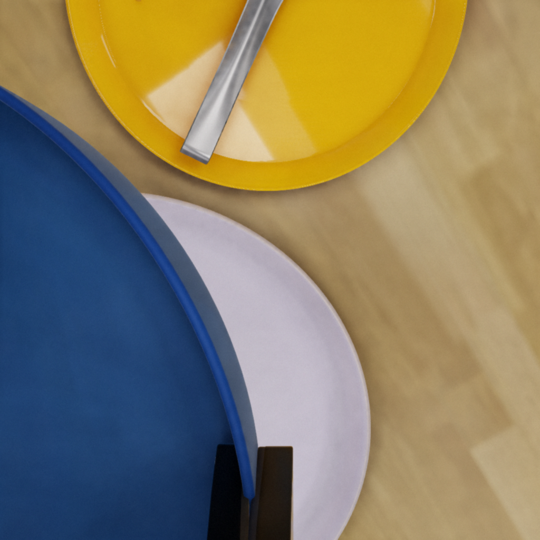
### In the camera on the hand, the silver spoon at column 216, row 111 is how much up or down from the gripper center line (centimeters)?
up 6.9

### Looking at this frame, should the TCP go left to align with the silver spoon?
Yes.

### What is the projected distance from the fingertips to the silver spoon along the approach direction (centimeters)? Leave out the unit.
16.8

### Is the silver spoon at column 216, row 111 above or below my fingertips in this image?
Above.

